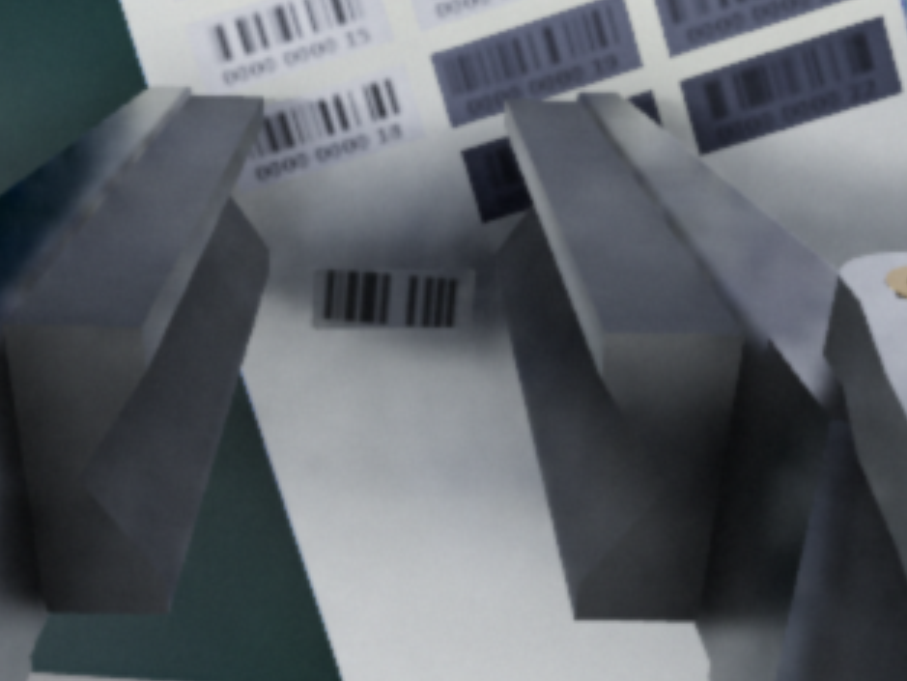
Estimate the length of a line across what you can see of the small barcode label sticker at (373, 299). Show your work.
Actual size ~ 1.8 cm
Opposite edges: (313, 299), (471, 299)
Apparent size = 471 - 313 = 158 px
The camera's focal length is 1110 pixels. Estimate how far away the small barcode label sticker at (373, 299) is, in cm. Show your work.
Depth = focal length * actual size / apparent size = 1110 * 1.8 / 158 = 12.6 cm
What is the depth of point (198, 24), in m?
0.125
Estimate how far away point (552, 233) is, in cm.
8.0
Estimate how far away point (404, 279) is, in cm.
12.4
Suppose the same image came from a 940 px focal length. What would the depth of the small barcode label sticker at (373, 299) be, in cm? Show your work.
Depth = focal length * actual size / apparent size = 940 * 1.8 / 158 = 10.7 cm
